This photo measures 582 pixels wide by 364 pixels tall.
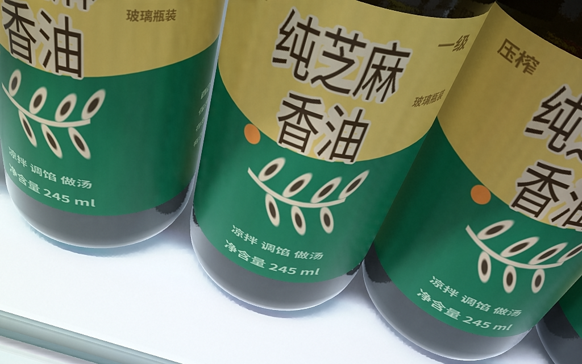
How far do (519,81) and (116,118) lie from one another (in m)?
0.099

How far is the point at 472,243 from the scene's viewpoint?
0.139 meters

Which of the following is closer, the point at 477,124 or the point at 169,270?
the point at 477,124

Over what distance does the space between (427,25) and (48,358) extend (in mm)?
135

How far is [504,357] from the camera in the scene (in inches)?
7.02

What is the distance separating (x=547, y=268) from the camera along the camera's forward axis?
137mm

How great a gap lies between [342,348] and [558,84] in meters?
0.101

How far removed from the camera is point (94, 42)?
12.0 centimetres

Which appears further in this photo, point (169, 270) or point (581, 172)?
point (169, 270)

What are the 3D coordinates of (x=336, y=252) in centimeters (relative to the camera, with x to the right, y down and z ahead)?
(1.3, 2.0, 14.9)

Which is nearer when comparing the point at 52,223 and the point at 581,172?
the point at 581,172

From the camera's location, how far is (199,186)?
0.159m

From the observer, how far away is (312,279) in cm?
15.5

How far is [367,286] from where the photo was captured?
0.178 m

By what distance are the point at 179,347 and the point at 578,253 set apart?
11.4cm

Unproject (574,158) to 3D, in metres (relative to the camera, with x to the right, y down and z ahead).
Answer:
(0.064, -0.005, 0.116)

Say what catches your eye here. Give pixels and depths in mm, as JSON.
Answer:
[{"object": "bottle", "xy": [286, 149], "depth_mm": 125}]

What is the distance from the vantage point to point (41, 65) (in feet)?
0.409
